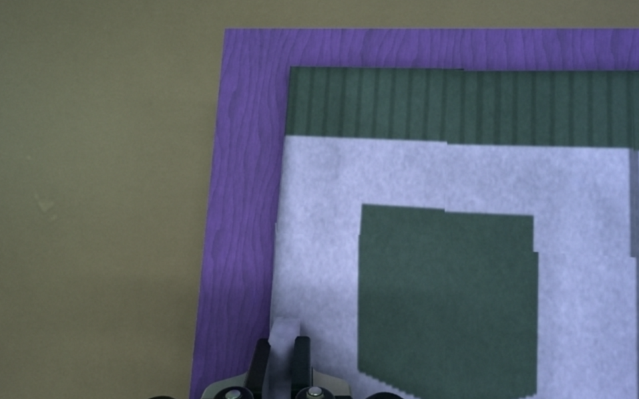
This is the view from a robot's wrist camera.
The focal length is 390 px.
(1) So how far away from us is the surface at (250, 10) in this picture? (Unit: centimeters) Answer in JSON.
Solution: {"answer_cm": 27}
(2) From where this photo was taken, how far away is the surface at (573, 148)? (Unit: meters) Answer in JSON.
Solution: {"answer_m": 0.15}
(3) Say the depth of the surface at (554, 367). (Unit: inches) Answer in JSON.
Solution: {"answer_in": 6}
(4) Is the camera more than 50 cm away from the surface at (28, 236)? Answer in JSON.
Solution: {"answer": false}
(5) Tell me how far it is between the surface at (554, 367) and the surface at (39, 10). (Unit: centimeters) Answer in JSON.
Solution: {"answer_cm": 39}
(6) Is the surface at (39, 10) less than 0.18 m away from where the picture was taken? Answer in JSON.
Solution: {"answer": false}
